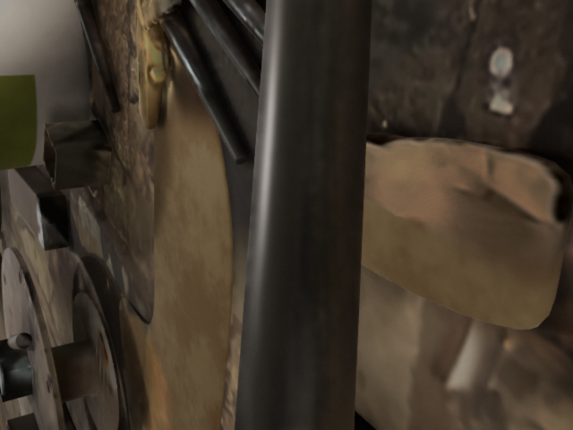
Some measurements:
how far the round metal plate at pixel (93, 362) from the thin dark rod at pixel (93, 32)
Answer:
0.465m
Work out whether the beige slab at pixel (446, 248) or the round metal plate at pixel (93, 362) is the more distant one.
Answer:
It would be the round metal plate.
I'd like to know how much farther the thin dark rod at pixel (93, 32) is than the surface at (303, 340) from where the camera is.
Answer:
Around 0.629m deeper.
